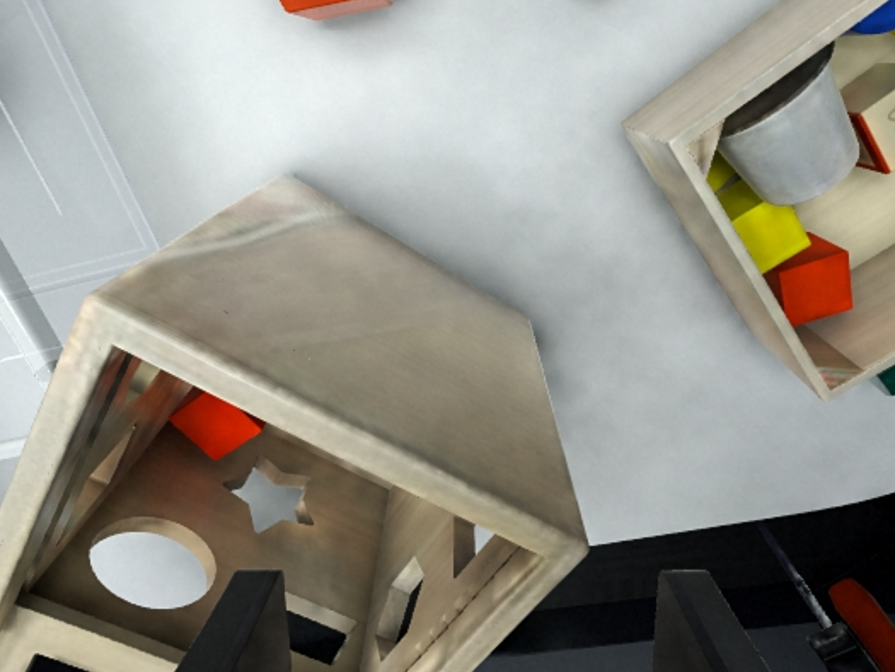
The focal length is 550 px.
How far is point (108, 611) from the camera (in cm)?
18.7
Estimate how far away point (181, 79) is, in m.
0.231
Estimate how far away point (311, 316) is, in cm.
15.9
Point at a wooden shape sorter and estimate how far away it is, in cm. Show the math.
Position in the image: (394, 418)
Endpoints: (27, 440), (560, 440)
Size in the image = 560 - 27 = 533 px
Actual size ≈ 14.6 cm
Depth = focal length × actual size / size in the image = 550 × 14.6 / 533 = 15.1 cm
